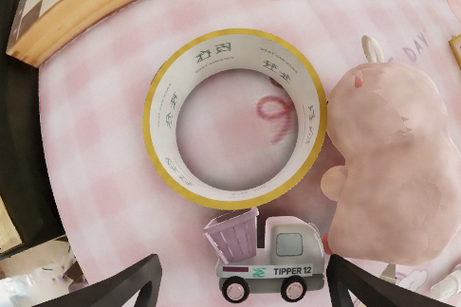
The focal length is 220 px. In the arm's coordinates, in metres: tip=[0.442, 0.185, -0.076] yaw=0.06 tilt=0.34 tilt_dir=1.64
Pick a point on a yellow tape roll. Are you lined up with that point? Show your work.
Yellow tape roll: pixel (160, 110)
Going straight down, the gripper lands at: (244, 250)
Offset right in the picture ≈ -0.042 m
Offset up in the picture ≈ 0.080 m
Picture right, in the arm's axes = (cos(yaw), sin(yaw)) = (cos(0.06), sin(0.06)) = (0.998, 0.060)
Picture up, in the arm's axes = (-sin(yaw), cos(yaw)) = (-0.060, 0.998)
Move = offset right * picture right + offset up * picture up = -0.042 * (0.998, 0.060) + 0.080 * (-0.060, 0.998) = (-0.047, 0.077) m
Target = tip + move = (0.442, 0.185) + (-0.047, 0.077) = (0.395, 0.262) m
Distance to move = sqrt((-0.047)^2 + 0.077^2) = 0.090 m
Lined up (within 0.02 m)? 0.090 >= 0.02, so no
